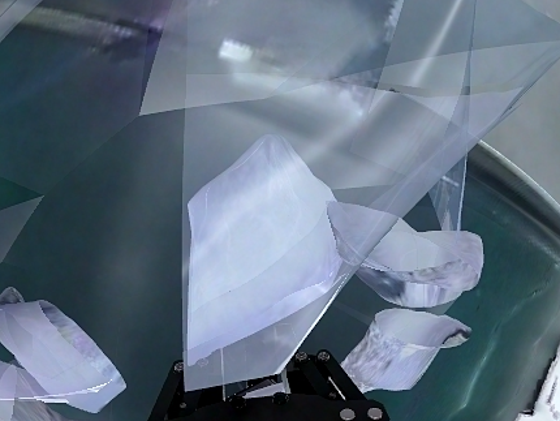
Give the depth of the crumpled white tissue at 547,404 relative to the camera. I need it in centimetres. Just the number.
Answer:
21
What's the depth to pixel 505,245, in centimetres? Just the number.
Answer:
21
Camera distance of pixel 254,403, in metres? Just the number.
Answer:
0.12
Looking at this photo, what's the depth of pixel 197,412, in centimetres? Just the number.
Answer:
11
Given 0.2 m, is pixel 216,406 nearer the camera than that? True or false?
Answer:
true
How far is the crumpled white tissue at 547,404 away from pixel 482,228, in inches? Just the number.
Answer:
7
